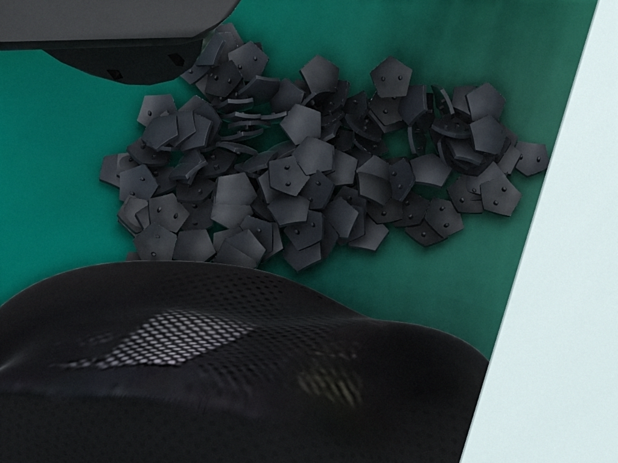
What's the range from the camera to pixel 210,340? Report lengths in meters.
0.857

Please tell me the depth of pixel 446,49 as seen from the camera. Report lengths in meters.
1.010

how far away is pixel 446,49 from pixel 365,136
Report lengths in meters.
0.073

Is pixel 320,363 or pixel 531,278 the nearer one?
pixel 531,278

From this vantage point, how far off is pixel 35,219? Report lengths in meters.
0.966

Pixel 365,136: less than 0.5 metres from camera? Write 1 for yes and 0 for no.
0

